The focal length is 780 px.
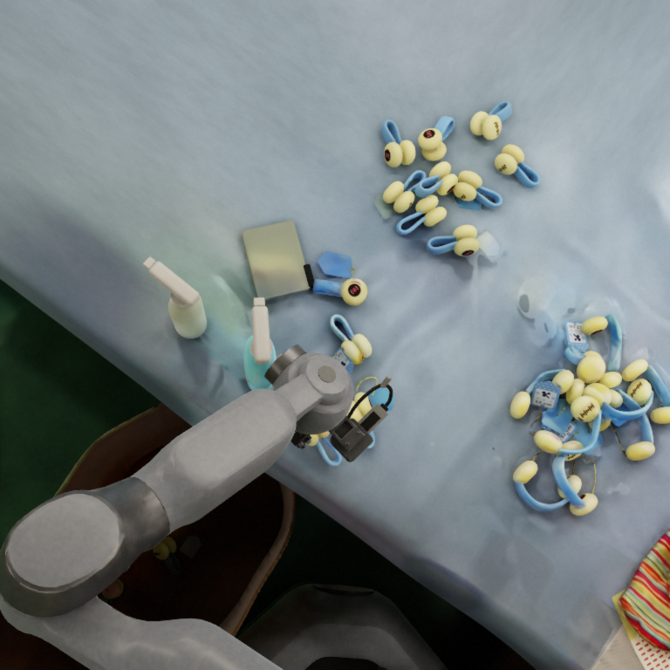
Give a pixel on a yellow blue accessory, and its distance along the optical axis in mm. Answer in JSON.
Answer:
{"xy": [586, 413], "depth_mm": 1267}

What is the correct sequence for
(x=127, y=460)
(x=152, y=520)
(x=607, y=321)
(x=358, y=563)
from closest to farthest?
1. (x=152, y=520)
2. (x=607, y=321)
3. (x=127, y=460)
4. (x=358, y=563)

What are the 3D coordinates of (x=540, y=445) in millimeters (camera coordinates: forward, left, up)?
(1262, -331, -178)

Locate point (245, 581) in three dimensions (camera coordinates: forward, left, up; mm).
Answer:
(1855, 212, -585)

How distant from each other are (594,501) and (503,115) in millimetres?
686

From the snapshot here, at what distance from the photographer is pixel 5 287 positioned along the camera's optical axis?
76.92 inches

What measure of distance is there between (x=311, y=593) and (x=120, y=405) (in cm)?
65.8

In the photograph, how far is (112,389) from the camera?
6.325 feet

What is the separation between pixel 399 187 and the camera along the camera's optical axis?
1334 millimetres

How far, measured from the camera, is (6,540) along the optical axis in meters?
0.668

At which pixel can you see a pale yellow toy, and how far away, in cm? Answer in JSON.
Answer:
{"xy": [392, 137], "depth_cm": 136.6}

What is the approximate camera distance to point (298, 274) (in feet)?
4.302

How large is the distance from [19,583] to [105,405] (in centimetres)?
130.3

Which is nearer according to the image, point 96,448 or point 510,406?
point 510,406

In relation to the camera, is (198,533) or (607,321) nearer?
(607,321)

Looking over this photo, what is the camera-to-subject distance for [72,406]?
1909mm

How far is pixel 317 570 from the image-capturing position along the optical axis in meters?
1.887

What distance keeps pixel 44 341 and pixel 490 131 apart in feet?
3.933

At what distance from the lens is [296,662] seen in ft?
5.104
